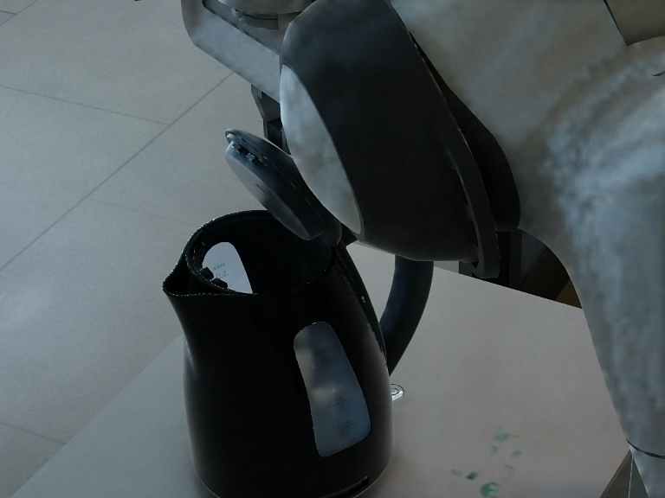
Can you estimate how far the spot at (295,252) is from the spot at (442,198)? (in centimeters)
Approximately 71.8 centimetres
Tell me the distance between the camera and the spot at (295,252). (in centimeters)
Approximately 126.2 centimetres
What is the distance between the camera and the black kettle @ (266,377)? (in centimeters)
Approximately 116.5 centimetres
